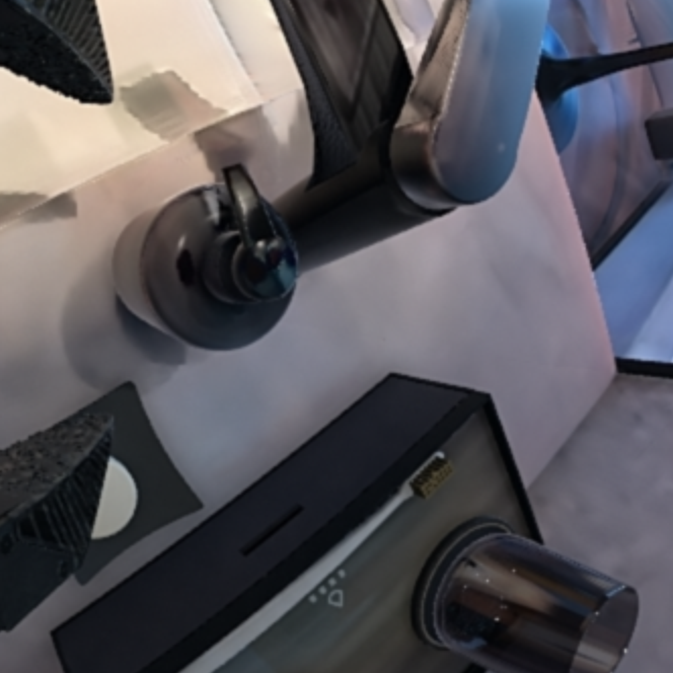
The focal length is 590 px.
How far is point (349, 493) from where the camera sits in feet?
0.964

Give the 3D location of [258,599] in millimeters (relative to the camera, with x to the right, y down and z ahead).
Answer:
(-36, 119, 250)

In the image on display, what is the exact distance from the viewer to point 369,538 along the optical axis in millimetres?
288

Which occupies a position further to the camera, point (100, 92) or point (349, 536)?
point (349, 536)

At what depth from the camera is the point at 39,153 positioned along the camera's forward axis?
31.6 cm

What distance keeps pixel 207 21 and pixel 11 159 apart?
0.182m

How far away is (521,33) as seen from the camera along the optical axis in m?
0.183

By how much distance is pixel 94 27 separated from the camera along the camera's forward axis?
138 mm

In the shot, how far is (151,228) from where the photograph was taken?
21.5cm

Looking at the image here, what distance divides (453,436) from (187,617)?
0.165 meters

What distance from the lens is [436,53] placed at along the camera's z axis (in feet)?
0.585

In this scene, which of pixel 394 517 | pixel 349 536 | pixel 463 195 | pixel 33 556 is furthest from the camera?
pixel 394 517

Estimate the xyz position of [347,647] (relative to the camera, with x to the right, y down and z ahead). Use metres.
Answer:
(0.004, 0.166, 0.288)

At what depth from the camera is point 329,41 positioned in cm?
19.2

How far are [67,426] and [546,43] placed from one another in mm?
1927

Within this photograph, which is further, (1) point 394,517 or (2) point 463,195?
(1) point 394,517

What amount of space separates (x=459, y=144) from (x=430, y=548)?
8.82 inches
